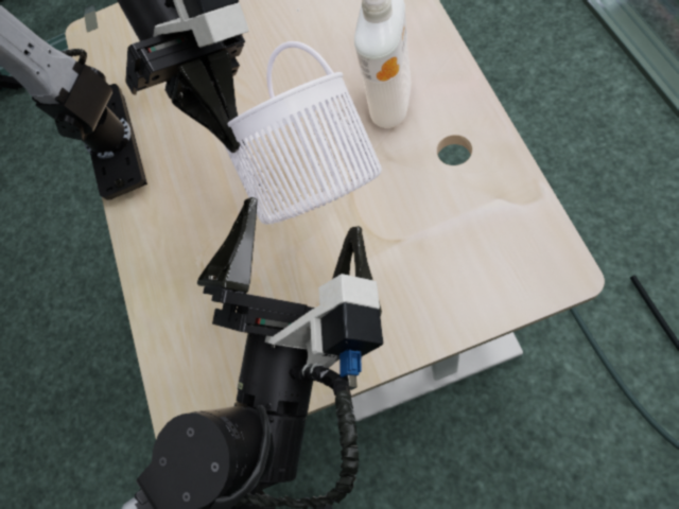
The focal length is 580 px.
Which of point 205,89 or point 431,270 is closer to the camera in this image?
point 205,89

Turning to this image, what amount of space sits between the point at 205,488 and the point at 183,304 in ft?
1.577

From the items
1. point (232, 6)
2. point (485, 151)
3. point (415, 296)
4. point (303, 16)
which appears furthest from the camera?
point (303, 16)

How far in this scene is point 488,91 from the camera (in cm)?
83.6

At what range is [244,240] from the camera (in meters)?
0.417

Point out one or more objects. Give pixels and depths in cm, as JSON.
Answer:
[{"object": "small white basket", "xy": [275, 111], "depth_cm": 44.5}, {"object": "white pump bottle", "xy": [389, 57], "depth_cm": 70.1}]

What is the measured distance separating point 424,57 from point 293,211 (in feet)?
1.660

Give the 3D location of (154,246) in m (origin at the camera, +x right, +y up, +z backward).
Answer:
(-0.271, 0.012, -0.843)

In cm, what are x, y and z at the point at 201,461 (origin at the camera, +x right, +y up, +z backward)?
(-8.4, -12.6, -35.1)

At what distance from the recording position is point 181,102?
497 millimetres

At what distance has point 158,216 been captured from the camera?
860 mm

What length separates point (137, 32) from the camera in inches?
18.82

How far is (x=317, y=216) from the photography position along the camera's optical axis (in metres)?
0.814

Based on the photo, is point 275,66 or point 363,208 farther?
point 275,66

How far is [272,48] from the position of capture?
93.5 cm

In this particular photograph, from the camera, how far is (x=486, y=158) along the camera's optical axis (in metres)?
0.800

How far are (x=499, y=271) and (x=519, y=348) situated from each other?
0.615 meters

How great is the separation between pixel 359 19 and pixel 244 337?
43.1 centimetres
